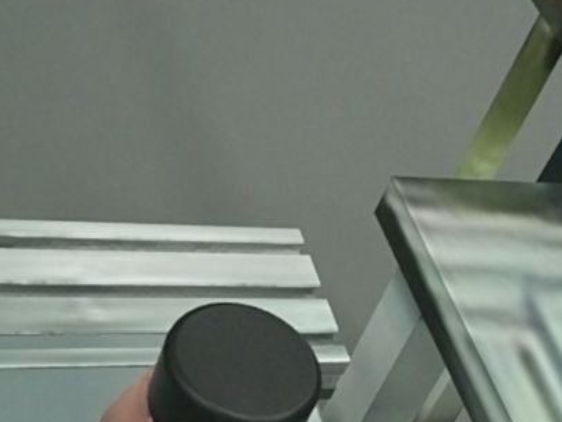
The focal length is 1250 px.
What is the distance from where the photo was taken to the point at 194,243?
24.56 inches

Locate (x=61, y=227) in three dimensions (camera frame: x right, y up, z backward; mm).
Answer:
(-104, -8, -595)

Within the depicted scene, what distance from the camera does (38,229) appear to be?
0.590m

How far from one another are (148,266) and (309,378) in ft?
0.941

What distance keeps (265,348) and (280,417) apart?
0.071ft

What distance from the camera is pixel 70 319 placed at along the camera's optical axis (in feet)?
1.819

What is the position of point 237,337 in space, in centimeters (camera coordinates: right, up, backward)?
(-1.1, -3.2, -31.9)

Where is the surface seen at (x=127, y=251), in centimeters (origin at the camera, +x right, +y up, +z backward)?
(-7.3, -1.9, -59.8)

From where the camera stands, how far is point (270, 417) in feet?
0.994

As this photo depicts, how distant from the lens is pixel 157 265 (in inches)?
23.49

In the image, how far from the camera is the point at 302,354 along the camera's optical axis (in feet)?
1.055

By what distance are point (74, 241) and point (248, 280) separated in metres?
0.085

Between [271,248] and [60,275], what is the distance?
0.387ft

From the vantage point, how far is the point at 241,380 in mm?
308

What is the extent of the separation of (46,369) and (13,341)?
0.065 feet

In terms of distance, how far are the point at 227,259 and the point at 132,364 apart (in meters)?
0.089

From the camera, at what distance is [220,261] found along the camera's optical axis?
0.612m

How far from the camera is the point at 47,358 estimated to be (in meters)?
0.534
